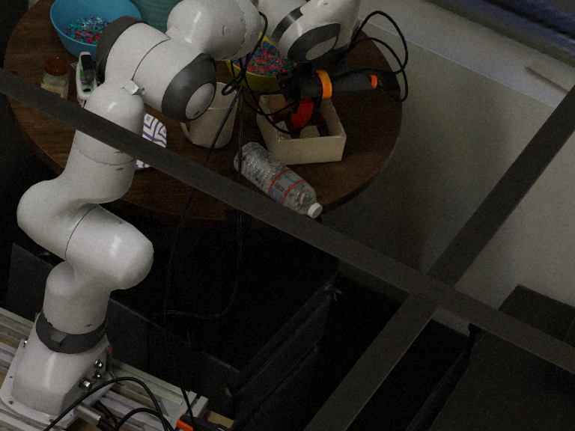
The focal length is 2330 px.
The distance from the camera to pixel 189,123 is 4.39 meters.
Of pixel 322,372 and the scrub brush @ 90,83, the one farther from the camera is pixel 322,372.
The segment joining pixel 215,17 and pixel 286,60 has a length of 0.73 meters.
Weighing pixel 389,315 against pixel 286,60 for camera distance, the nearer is pixel 286,60.
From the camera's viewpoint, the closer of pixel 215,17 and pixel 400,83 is pixel 215,17.
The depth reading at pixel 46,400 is 4.06 meters.
